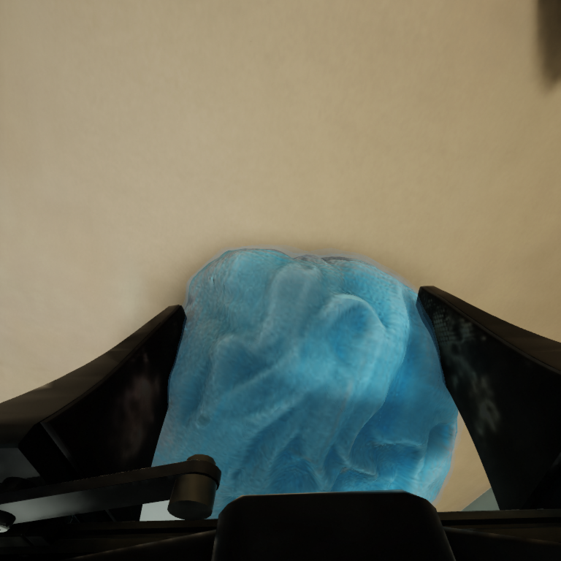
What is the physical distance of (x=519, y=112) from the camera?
125mm

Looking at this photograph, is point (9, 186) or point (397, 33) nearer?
point (397, 33)

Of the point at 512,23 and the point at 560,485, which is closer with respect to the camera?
the point at 560,485

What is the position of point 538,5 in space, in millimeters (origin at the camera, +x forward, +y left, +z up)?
(108, -100, 107)

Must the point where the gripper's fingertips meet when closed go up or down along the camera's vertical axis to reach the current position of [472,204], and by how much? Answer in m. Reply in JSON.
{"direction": "up", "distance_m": 0.054}

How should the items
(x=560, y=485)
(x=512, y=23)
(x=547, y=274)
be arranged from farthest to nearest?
(x=547, y=274) > (x=512, y=23) > (x=560, y=485)

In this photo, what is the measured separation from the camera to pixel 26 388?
22.0 centimetres

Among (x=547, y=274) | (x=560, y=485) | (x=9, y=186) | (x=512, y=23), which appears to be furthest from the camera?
(x=547, y=274)

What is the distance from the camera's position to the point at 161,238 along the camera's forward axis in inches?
6.15

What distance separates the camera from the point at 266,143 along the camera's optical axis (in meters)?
0.13

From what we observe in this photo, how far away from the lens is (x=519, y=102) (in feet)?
0.41

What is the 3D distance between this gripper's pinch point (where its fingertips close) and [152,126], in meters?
0.11

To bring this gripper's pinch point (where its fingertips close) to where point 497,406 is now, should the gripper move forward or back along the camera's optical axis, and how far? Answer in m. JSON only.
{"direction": "back", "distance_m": 0.046}

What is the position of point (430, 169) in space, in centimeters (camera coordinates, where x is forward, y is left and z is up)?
(13.8, -7.5, 5.5)

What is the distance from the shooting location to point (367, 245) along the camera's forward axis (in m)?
0.16

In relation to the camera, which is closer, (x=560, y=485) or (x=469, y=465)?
(x=560, y=485)

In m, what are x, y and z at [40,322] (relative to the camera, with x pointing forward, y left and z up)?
(0.187, 0.162, -0.028)

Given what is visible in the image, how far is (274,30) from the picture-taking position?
112 millimetres

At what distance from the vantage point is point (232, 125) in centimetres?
12.8

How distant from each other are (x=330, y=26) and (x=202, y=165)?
0.257ft

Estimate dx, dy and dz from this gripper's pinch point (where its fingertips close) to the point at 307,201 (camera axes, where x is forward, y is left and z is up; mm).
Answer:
(24, -6, 55)

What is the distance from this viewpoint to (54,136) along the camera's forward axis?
0.13 m

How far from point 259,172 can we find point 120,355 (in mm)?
102

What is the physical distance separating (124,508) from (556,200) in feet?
0.74

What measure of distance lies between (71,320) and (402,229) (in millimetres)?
217

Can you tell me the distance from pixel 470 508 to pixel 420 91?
1.443 ft

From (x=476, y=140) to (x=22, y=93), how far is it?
0.683 feet
